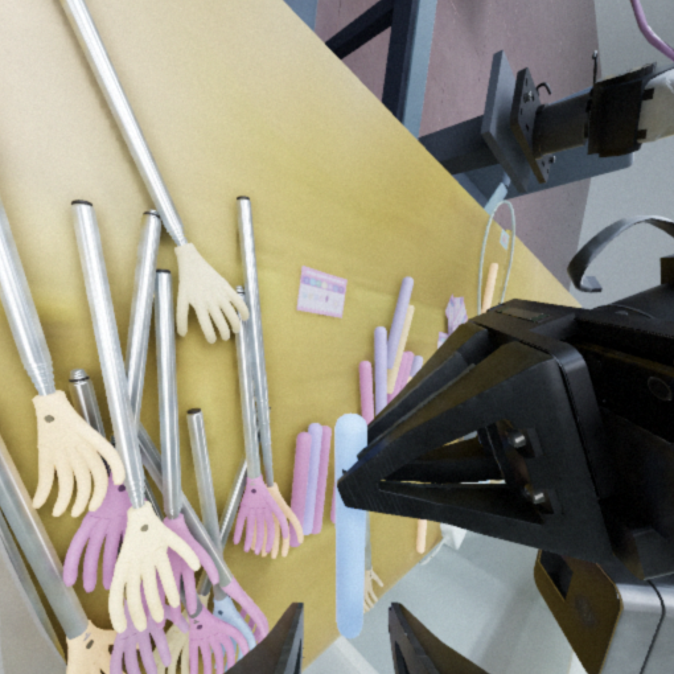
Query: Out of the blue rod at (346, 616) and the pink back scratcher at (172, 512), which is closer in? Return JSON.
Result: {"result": "blue rod"}
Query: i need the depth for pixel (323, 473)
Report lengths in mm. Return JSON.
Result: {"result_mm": 288}
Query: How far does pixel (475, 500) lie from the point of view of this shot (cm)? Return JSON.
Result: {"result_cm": 10.7}
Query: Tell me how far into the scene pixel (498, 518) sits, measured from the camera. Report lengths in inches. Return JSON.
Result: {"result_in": 3.9}
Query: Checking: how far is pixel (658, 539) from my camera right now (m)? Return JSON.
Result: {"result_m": 0.078}
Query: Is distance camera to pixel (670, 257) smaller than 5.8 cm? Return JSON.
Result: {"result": false}
